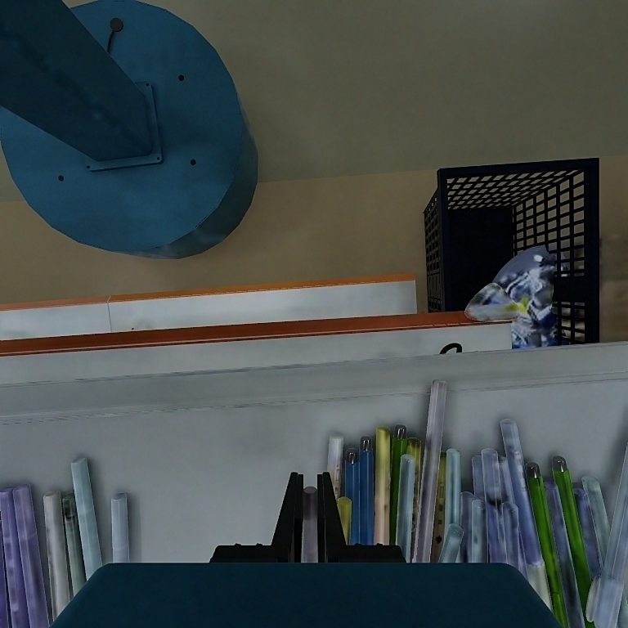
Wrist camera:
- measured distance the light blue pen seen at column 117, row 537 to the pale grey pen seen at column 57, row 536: 4.0 cm
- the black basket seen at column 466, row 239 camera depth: 106.9 cm
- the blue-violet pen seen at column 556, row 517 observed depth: 22.1 cm
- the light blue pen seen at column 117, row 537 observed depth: 22.1 cm
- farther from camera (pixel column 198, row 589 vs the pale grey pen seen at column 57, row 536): The pale grey pen seen at column 57, row 536
